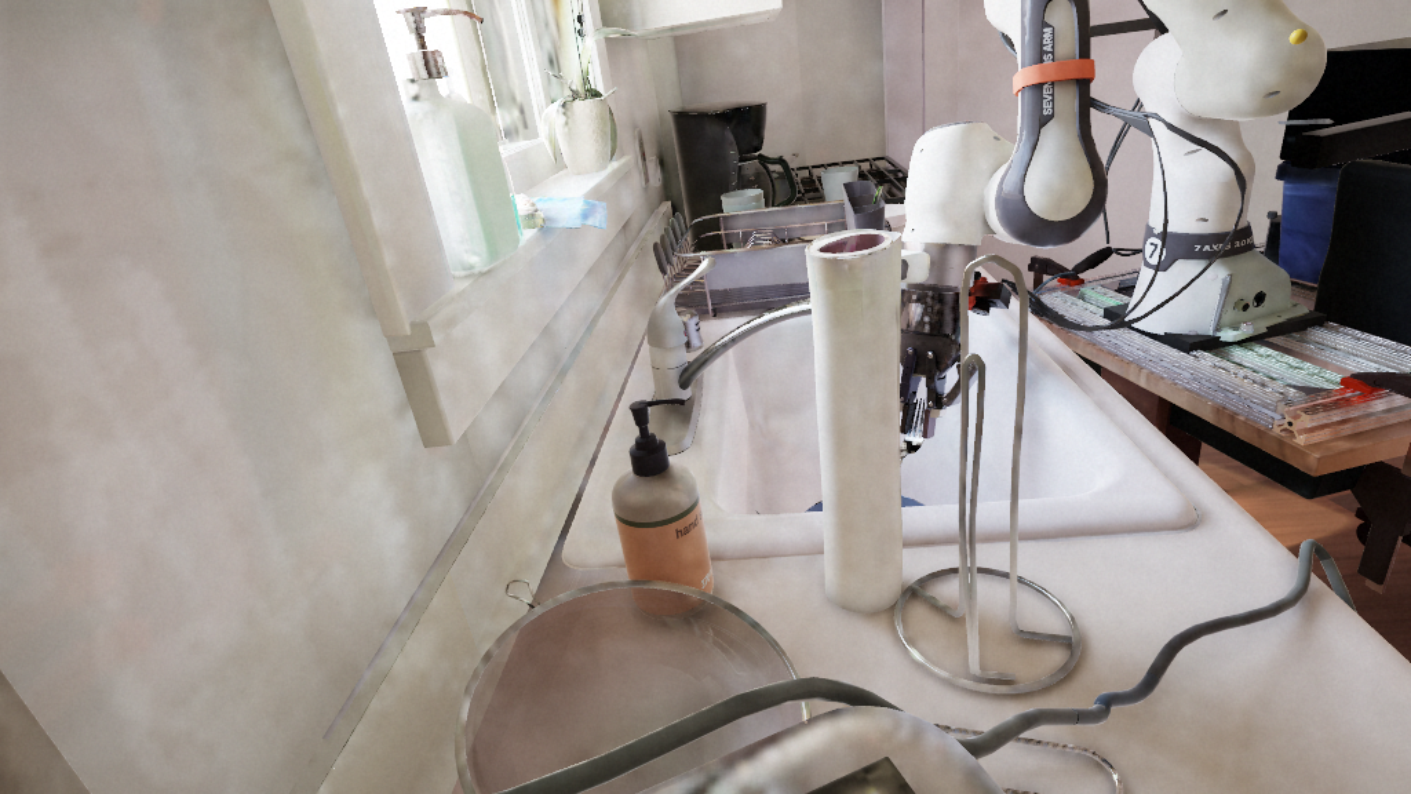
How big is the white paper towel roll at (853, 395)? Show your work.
Actual span ≈ 28.3 cm
Edges: (853, 230), (853, 611)
Apparent span = 611 - 230 = 381 px
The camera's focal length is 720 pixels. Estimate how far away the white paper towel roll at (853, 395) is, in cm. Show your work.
Distance = focal length × actual span / apparent span = 720 × 28.3 / 381 = 53.5 cm
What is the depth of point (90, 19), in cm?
29.5
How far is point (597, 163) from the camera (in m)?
1.128
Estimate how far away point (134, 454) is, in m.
0.297
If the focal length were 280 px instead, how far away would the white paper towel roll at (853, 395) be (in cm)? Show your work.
Distance = focal length × actual span / apparent span = 280 × 28.3 / 381 = 20.8 cm
